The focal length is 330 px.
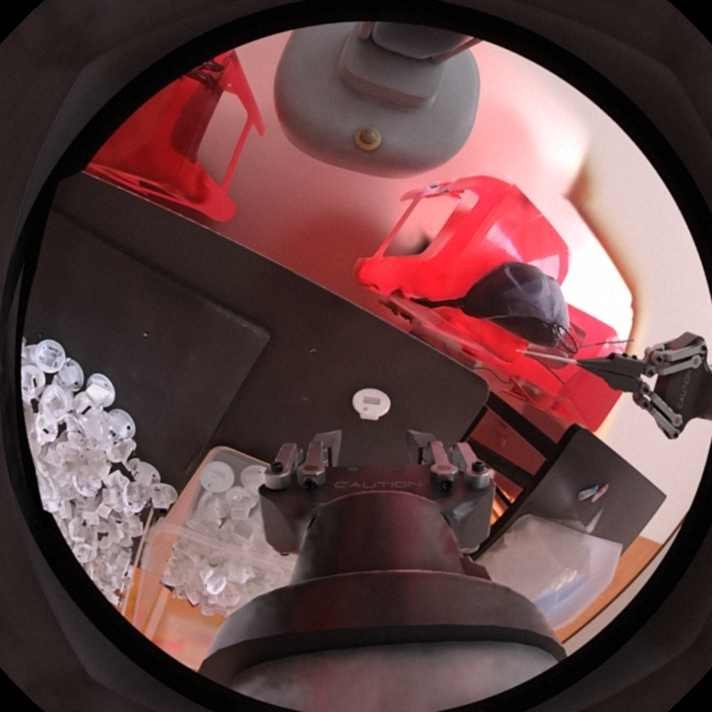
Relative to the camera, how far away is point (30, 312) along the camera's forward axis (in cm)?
20.6

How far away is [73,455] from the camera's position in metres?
0.225

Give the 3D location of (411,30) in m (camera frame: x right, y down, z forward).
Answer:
(0.090, -0.525, 0.334)

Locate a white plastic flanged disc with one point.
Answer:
(373,402)

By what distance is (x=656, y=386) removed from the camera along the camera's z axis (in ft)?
0.653

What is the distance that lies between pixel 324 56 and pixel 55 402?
34.26 inches

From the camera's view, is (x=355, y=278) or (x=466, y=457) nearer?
(x=466, y=457)

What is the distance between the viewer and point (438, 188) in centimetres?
69.1

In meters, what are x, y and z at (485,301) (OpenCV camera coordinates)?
(0.240, -0.101, 0.565)

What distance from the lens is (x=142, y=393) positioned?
256 millimetres

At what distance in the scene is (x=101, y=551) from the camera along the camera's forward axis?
0.250 metres

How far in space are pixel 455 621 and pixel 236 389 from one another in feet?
0.883

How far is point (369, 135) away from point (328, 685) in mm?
813

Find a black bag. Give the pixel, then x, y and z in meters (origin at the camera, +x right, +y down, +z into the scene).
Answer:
(512, 306), at (0.285, -0.091, 0.544)

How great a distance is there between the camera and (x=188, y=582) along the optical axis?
251 millimetres

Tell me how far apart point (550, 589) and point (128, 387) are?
0.748 meters

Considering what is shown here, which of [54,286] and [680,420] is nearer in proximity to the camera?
[680,420]

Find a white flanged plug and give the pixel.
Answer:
(122, 452)

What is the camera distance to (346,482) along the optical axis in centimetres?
12.2

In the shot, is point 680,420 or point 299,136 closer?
point 680,420
